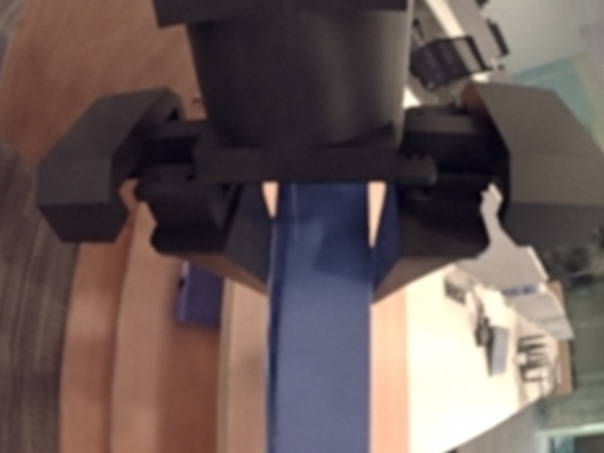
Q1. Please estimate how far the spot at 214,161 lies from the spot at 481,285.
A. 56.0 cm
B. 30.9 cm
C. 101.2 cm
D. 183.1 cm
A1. D

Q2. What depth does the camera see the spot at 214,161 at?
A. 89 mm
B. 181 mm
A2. A

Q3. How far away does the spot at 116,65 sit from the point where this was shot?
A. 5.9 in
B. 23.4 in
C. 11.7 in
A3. B

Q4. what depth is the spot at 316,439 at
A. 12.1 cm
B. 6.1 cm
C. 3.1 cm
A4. A

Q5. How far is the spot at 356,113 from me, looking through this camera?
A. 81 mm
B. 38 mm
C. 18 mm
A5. A

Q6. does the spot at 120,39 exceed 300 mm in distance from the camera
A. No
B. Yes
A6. B

